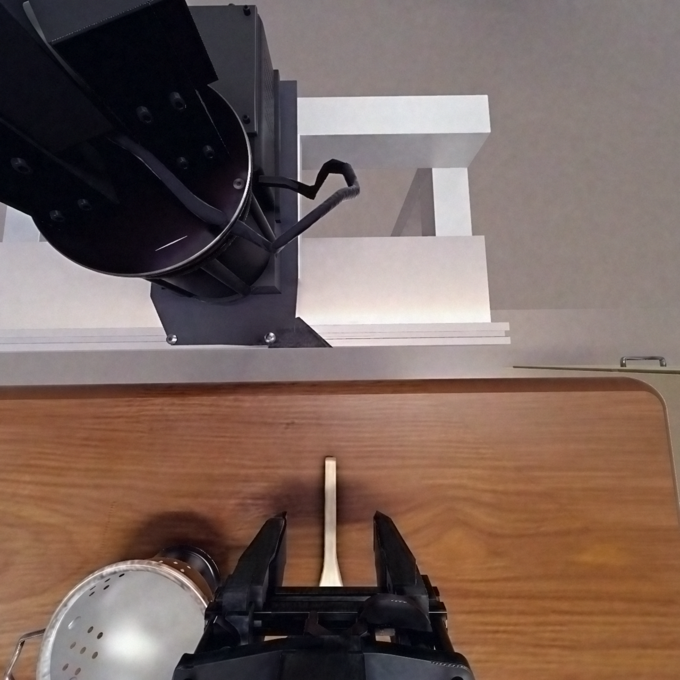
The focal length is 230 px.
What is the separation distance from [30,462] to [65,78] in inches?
9.61

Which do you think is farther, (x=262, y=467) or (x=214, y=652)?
(x=262, y=467)

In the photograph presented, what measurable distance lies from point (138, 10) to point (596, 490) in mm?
327

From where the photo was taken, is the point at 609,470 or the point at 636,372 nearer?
the point at 609,470

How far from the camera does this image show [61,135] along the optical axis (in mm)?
76

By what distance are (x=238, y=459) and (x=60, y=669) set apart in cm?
12.8

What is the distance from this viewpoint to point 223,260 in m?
0.131

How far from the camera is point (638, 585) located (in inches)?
6.29

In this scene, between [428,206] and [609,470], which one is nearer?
[609,470]

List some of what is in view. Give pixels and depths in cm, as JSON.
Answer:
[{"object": "wooden slotted spatula", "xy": [330, 575], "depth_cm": 15.4}]

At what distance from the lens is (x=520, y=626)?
158mm

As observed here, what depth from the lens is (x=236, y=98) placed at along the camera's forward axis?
147 mm

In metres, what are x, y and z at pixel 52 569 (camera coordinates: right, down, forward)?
(-0.202, 0.162, 0.161)

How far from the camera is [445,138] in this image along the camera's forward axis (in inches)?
8.70

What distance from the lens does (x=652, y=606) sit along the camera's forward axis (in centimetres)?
15.9

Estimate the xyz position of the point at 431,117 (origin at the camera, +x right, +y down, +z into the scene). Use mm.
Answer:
(87, -211, 217)

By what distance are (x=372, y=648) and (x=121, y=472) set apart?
0.193 meters

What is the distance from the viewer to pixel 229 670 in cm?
7.6
